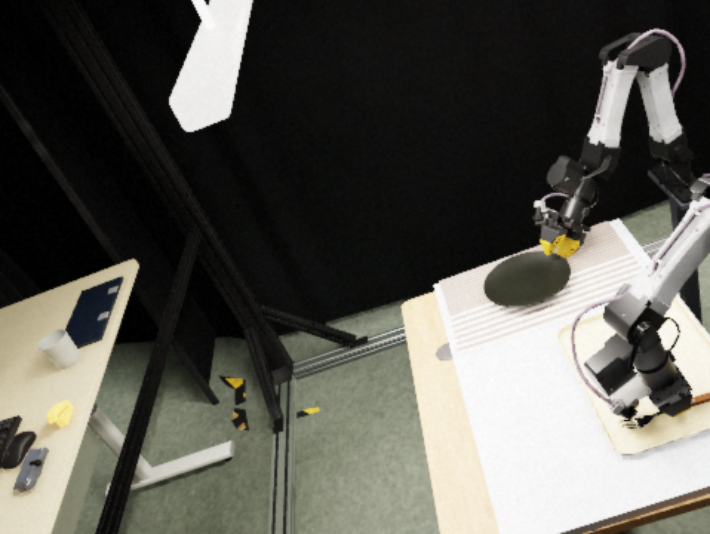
Please identify which of the spot at pixel (230, 195) and the black plate at (538, 272) is nearest the camera.
=> the black plate at (538, 272)
How far from the camera would you say the spot at pixel (430, 447) is? Round it.
=> 1.4 metres
So which is further, the spot at pixel (110, 223) or the spot at pixel (574, 508)?
=> the spot at pixel (110, 223)
What distance is there between the black plate at (538, 272) and the spot at pixel (18, 120)? Round it.
=> 1.7 metres
Roughly how far is the spot at pixel (430, 447) from the spot at pixel (110, 223) in the actual scene? Round it.
=> 1.7 metres
From this vantage point, how far off is the spot at pixel (146, 267)? Round it.
=> 2.8 metres
please estimate depth for the spot at pixel (82, 349)
Round it.
=> 2.1 metres
Measure how far the spot at pixel (146, 267) and the spot at pixel (230, 195) are from each other. Round it.
=> 0.4 metres
